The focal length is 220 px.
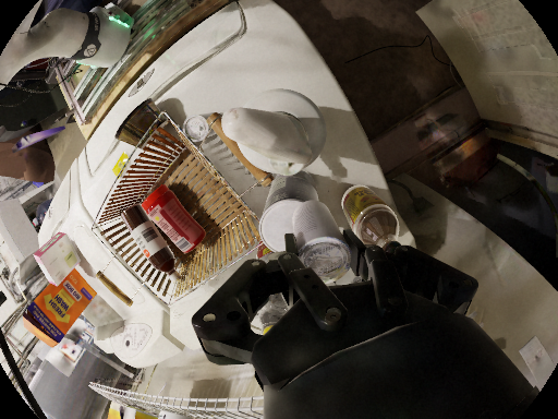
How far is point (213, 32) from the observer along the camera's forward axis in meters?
0.32

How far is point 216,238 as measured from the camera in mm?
443

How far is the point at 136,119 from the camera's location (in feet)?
0.95

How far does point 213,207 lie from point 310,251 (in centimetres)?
31.7

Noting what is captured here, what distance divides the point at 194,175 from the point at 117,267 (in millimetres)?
418

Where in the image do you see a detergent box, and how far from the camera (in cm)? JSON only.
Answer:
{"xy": [64, 297], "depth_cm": 45.5}

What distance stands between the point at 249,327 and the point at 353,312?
42mm

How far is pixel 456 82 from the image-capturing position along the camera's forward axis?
0.98m

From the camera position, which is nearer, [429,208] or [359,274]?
[359,274]

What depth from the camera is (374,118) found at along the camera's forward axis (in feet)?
3.80

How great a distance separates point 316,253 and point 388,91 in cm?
135.2

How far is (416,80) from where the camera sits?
1.03m

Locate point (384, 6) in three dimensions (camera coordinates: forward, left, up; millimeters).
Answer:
(834, -658, 1271)

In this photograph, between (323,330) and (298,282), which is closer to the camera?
(323,330)

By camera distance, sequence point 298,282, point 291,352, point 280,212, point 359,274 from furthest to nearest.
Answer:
point 280,212, point 359,274, point 298,282, point 291,352

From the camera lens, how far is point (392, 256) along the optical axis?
121 millimetres

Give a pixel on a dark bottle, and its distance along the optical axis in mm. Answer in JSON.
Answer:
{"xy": [158, 254], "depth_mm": 399}

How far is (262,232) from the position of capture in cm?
29.4

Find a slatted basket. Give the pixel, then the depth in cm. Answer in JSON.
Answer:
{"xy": [216, 117], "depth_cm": 23.7}

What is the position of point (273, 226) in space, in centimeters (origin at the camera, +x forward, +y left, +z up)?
(28.9, 0.8, -2.2)
